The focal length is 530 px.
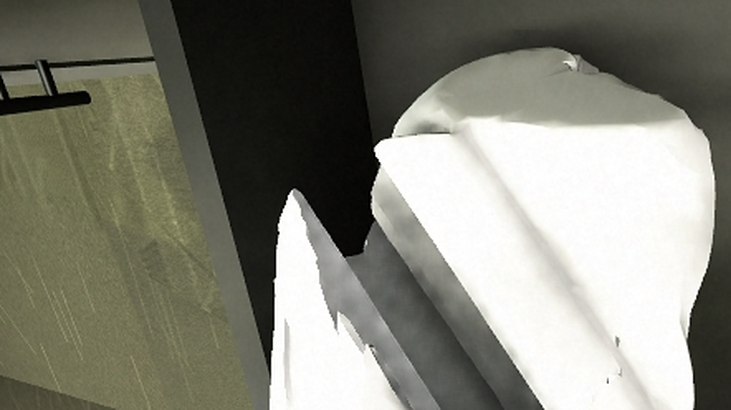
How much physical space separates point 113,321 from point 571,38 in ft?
6.414

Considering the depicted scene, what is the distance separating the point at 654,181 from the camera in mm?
86

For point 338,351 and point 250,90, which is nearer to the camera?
point 338,351

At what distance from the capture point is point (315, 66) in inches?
7.65

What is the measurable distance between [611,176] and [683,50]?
0.096m

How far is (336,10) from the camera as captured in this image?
0.205 metres

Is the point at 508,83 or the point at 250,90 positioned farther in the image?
the point at 250,90

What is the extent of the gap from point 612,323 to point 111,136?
1607 millimetres

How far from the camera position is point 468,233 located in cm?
9.1

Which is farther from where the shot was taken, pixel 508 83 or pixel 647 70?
pixel 647 70

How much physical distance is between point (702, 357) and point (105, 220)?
1.735 meters

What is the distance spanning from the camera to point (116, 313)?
181.9 cm

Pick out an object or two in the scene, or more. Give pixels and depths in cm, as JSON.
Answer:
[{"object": "crumpled white paper", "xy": [490, 242], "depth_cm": 9.0}]

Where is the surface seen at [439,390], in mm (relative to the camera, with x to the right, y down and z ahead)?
(19, 47, 127)

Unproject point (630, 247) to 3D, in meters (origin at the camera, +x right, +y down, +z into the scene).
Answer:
(0.046, 0.007, 0.085)

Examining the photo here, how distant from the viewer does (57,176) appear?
1.725 m

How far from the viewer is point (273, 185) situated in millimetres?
176

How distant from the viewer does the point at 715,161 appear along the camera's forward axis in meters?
0.157
